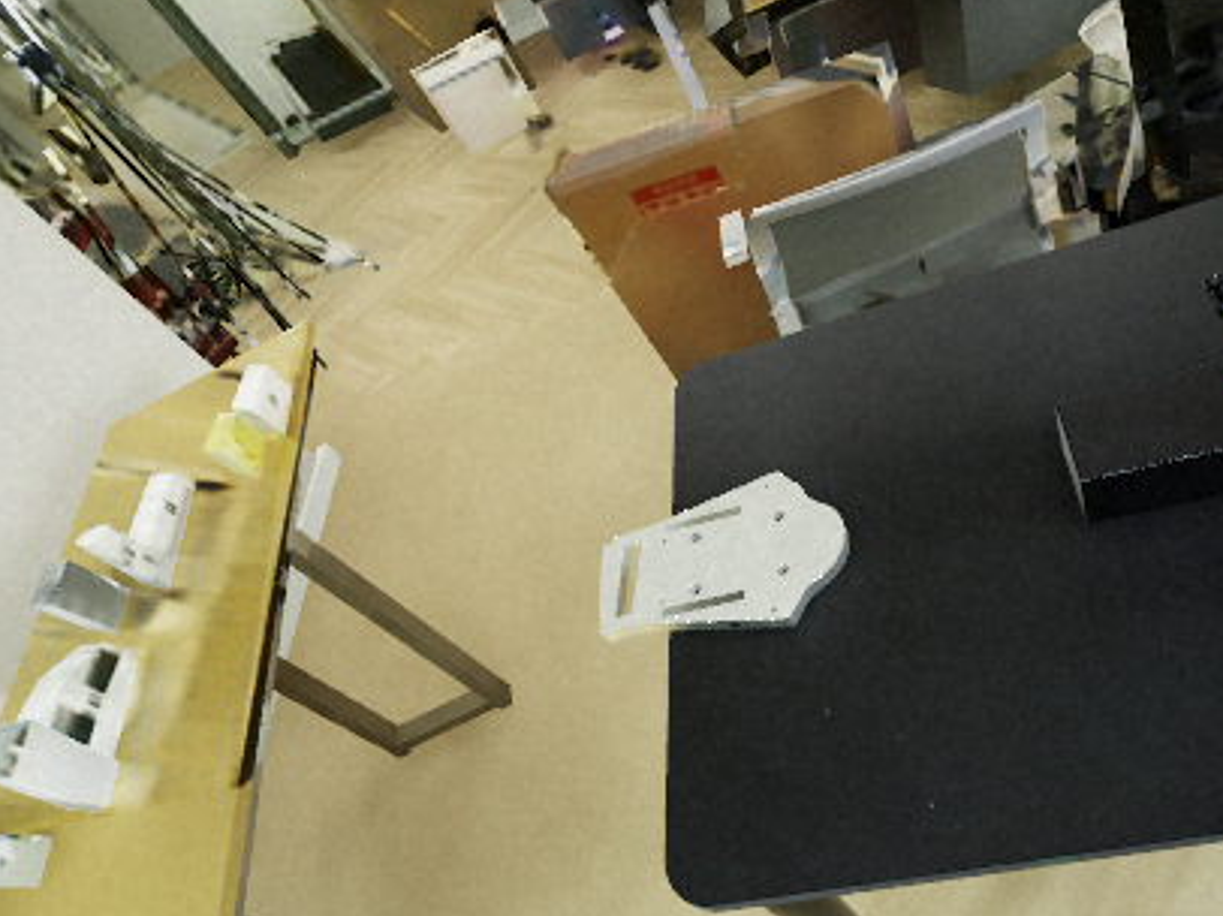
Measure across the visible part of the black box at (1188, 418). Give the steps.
True size ≈ 12.3 cm
Opposite edges: (1178, 370), (1205, 499)
Size in the image = √((1205 − 1178)² + (499 − 370)²) = 132 px
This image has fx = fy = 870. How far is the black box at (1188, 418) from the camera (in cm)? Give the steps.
Depth = focal length × true size ÷ size in the image = 870 × 12.3 ÷ 132 = 81.1 cm
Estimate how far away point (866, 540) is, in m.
0.928
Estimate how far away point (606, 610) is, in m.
0.980
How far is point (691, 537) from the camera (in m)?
0.999
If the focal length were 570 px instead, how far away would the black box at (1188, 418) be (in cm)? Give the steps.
Depth = focal length × true size ÷ size in the image = 570 × 12.3 ÷ 132 = 53.1 cm
